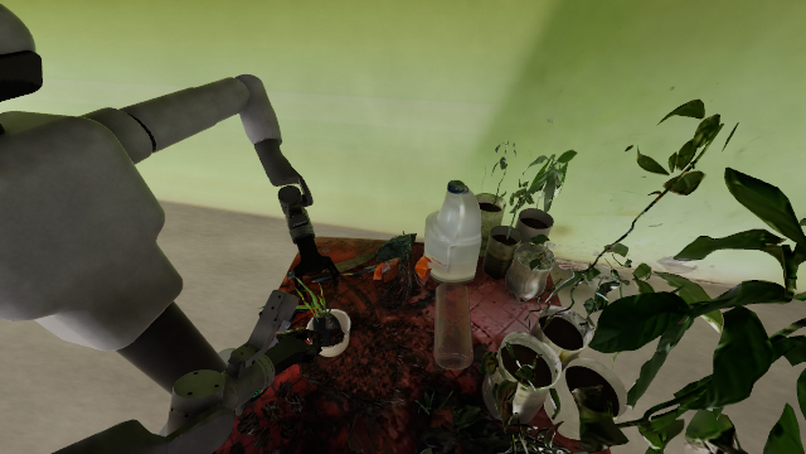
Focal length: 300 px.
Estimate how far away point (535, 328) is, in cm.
61.5
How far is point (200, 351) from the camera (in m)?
0.746
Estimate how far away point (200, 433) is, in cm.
35.3
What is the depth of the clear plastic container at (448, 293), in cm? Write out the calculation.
Actual size ≈ 20.2 cm
Opposite edges: (453, 282), (453, 369)
Size in the image = 369 - 282 = 87 px
Distance from the camera = focal length × actual size / size in the image = 300 × 20.2 / 87 = 69.7 cm
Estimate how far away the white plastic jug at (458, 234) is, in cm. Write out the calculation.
Actual size ≈ 14.9 cm
Opposite edges: (424, 234), (480, 234)
Size in the image = 480 - 424 = 56 px
Distance from the camera = focal length × actual size / size in the image = 300 × 14.9 / 56 = 79.8 cm
